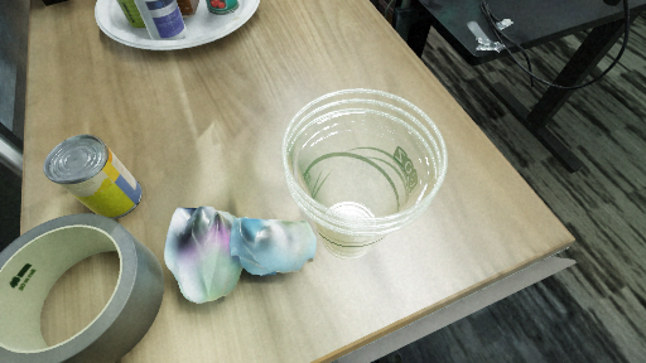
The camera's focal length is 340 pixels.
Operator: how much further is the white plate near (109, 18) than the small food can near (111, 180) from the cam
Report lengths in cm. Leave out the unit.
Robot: 15.9
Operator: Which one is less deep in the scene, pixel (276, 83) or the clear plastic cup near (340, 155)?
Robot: clear plastic cup near (340, 155)
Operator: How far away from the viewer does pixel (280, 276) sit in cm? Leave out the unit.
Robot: 28.4
